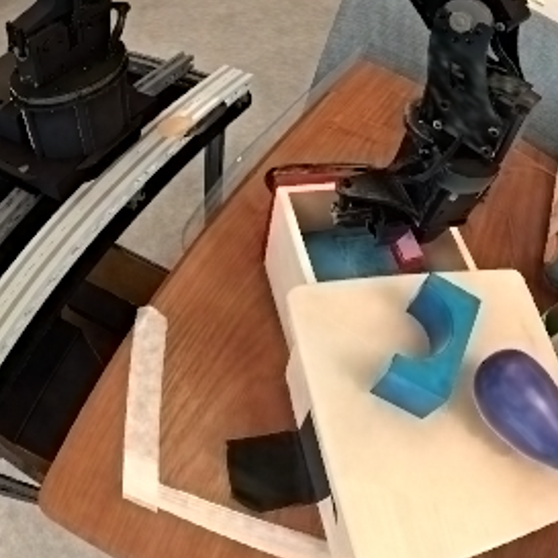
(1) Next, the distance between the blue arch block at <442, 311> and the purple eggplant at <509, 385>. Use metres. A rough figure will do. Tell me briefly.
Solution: It comes to 0.05 m.
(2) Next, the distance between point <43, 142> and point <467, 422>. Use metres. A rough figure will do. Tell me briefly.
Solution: It comes to 0.39 m.
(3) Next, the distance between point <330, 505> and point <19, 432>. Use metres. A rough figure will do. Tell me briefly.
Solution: It comes to 0.40 m.
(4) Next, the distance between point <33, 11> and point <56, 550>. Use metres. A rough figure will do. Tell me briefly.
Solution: It comes to 0.93 m.
